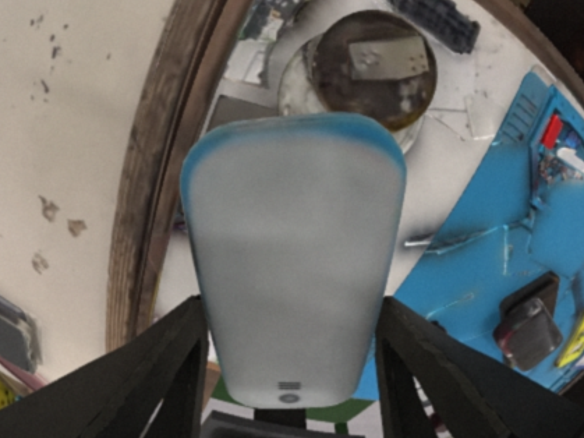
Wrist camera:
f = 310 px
how far left or right do the fingers have to go to be in line with the black phone located at x=548, y=289
a) left 23.0 cm b) right 23.0 cm
b)

How far past the fingertips, in the pointing direction, is the small round tin located at x=397, y=87?
a) 6.5 cm b) 4.6 cm
a)

Where's the small round tin located at x=397, y=87 relative to the claw, left or right?
a) right b) left
a)

Measured only along the gripper's pointing direction, how far away from the fingertips is the black phone located at x=548, y=289?
a) 16.4 cm b) 7.9 cm c) 3.8 cm d) 1.8 cm
b)

